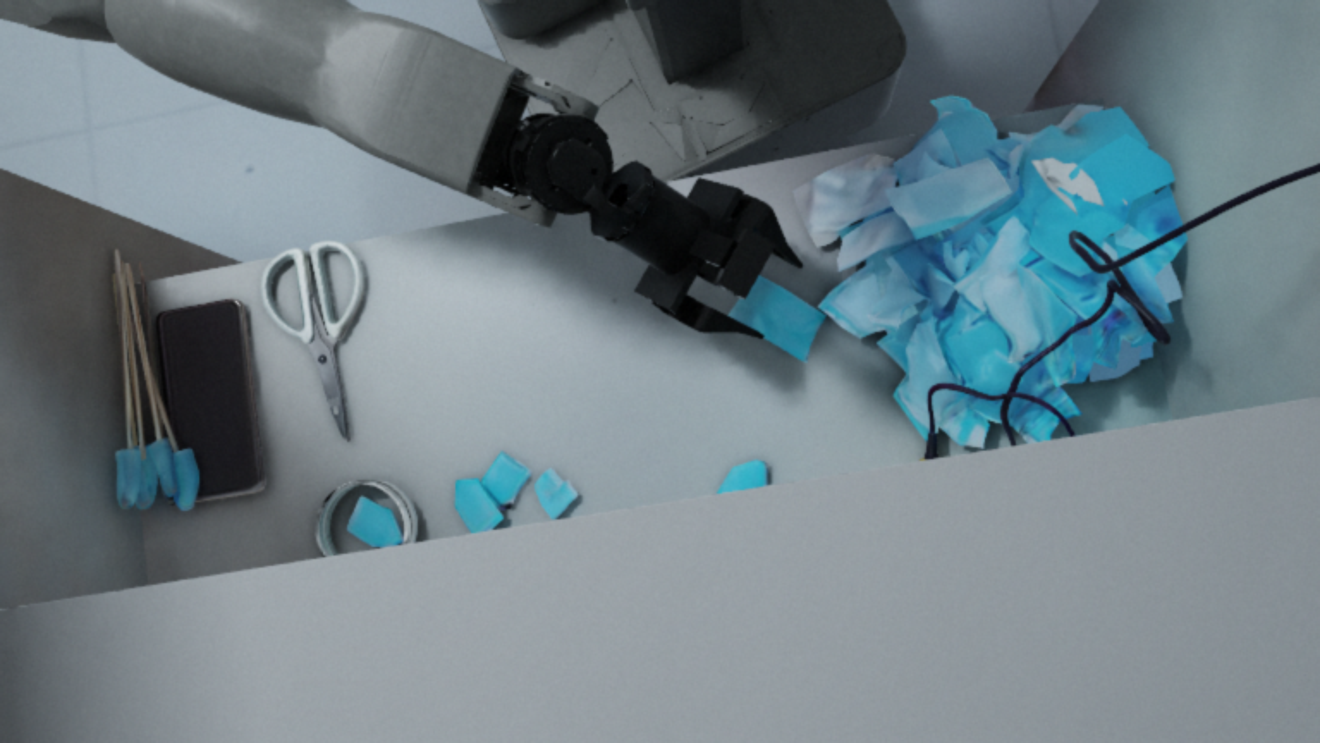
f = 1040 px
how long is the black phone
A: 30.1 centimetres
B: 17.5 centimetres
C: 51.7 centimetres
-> B
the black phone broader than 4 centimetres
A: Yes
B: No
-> A
